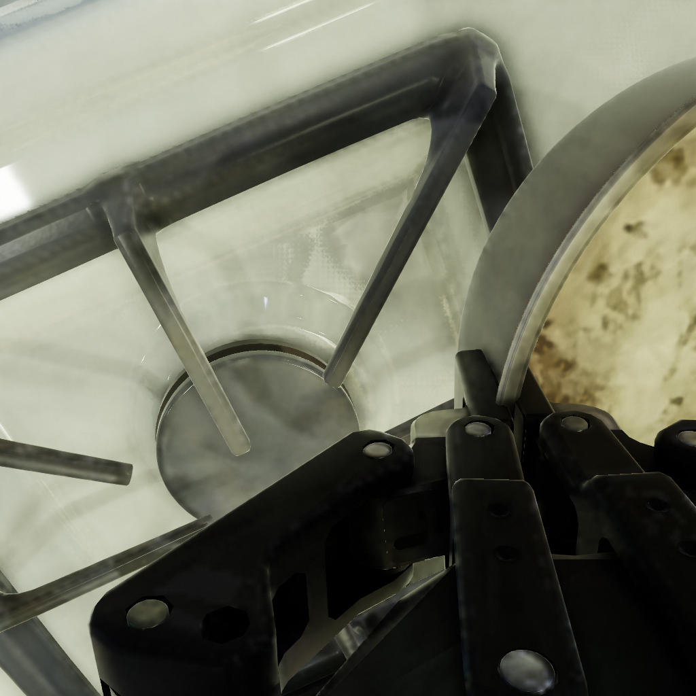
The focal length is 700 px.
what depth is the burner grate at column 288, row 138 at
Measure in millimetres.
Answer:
That's 224 mm.
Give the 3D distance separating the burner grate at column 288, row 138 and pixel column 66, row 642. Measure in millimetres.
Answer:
I get 229 mm.
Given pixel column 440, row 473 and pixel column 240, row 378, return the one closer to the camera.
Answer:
Pixel column 440, row 473.
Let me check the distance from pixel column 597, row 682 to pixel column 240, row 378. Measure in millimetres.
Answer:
Roughly 202 mm.
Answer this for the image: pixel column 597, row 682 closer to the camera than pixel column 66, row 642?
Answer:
yes
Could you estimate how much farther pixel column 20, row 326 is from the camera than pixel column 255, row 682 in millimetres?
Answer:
By about 179 mm.
